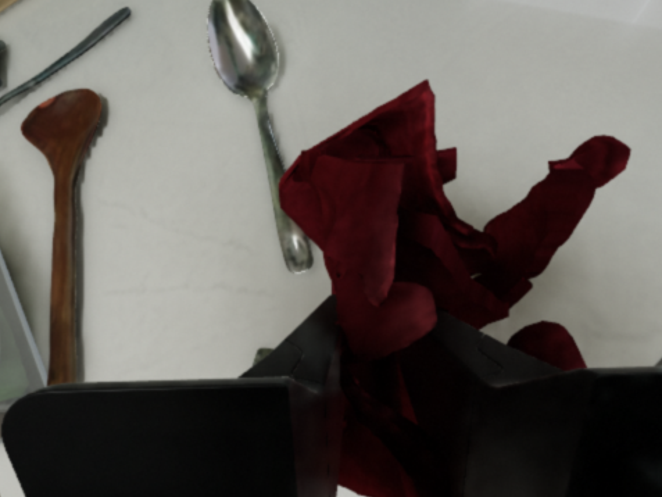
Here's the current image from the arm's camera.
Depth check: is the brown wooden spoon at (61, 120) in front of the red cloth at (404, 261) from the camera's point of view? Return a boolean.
False
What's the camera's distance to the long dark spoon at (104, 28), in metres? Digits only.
0.385
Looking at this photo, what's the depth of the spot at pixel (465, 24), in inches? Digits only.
12.3
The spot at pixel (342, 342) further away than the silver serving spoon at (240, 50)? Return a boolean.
False
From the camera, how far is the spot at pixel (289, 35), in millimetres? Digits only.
343
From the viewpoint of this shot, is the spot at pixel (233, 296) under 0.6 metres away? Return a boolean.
True
